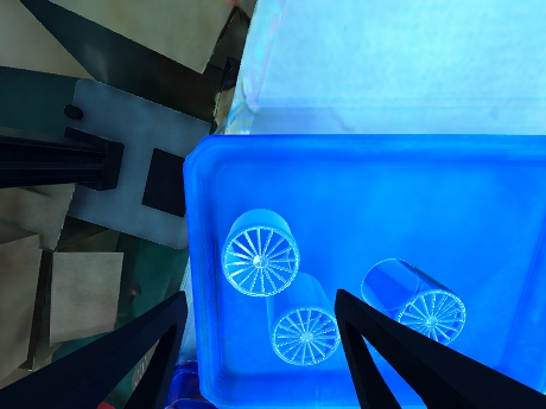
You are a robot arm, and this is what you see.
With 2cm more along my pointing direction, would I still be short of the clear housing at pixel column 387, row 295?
Yes
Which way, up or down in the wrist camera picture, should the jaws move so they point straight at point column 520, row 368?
Down
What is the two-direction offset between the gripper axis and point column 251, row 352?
Left 1.2cm, down 13.4cm
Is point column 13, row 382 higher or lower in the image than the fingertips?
Lower
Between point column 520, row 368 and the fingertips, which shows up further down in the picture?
Point column 520, row 368
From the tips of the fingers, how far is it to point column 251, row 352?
15.2cm
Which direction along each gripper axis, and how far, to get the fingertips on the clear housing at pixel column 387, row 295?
Right 9.9cm, down 4.2cm, forward 4.8cm
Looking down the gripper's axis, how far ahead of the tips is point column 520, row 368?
5.4cm
